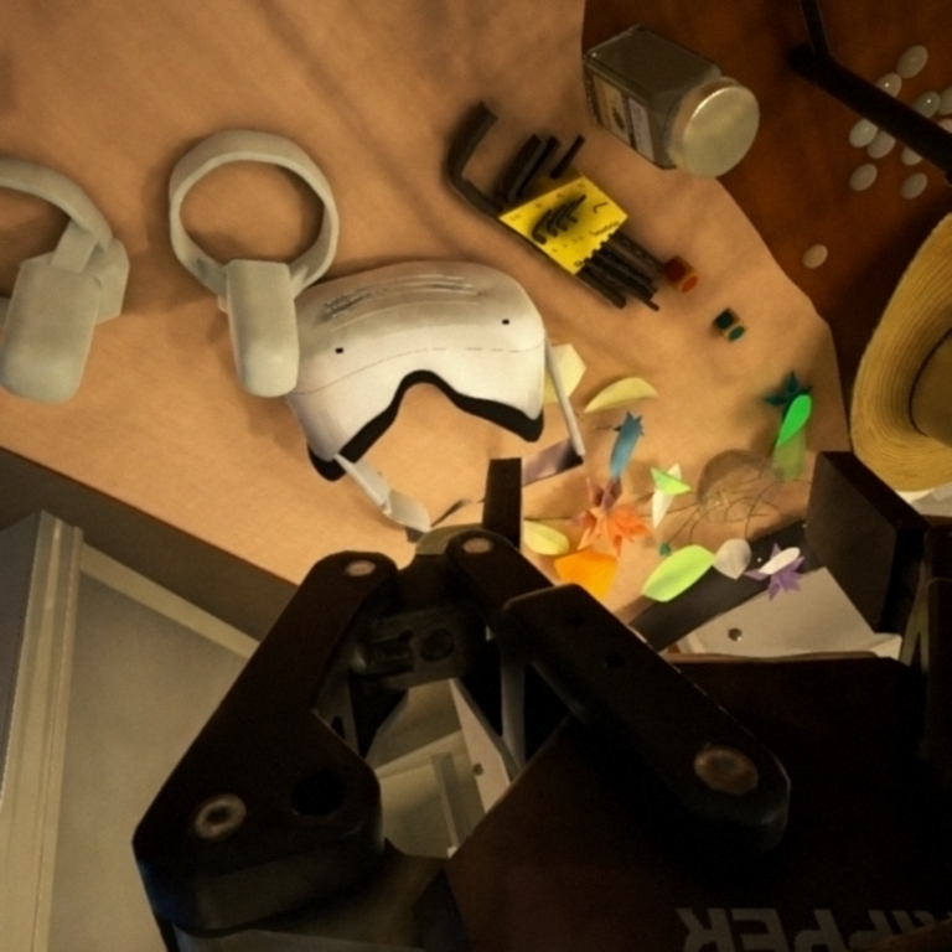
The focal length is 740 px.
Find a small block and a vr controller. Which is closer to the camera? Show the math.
Small block: at (682, 283), depth ≈ 52.1 cm
Vr controller: at (267, 372), depth ≈ 35.9 cm
Comparison: 35.9 < 52.1
Answer: vr controller
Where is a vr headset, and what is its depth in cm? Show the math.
Position in the image: (482, 343)
Endpoints: (306, 441), (546, 330)
Apparent size = √((546 - 306)² + (441 - 330)²) = 264 px
True size ≈ 16.3 cm
Depth = focal length × true size / apparent size = 740 × 16.3 / 264 = 45.7 cm
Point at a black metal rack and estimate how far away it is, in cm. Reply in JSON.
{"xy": [922, 133], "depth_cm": 37.1}
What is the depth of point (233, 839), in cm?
7.1
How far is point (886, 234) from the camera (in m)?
0.58
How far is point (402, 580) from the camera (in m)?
0.12
